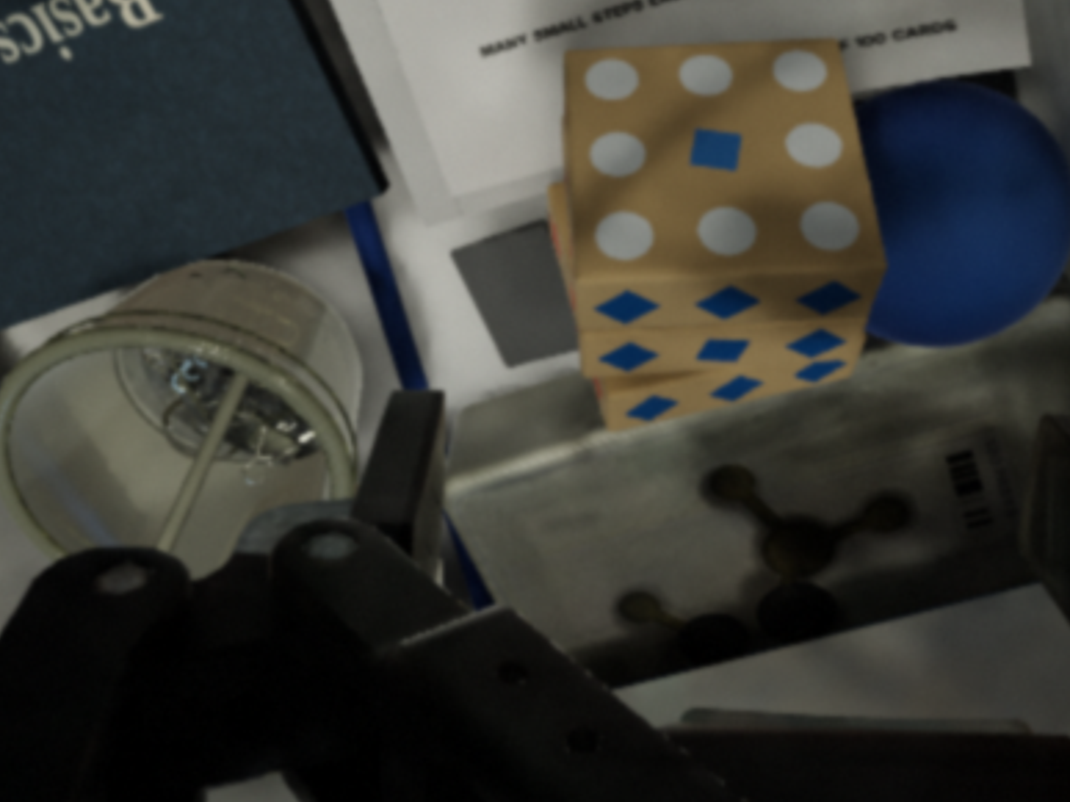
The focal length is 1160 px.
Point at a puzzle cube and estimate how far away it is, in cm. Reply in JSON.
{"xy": [764, 294], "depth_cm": 21.1}
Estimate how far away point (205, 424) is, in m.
0.326
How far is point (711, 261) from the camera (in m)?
0.207
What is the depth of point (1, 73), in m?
0.263
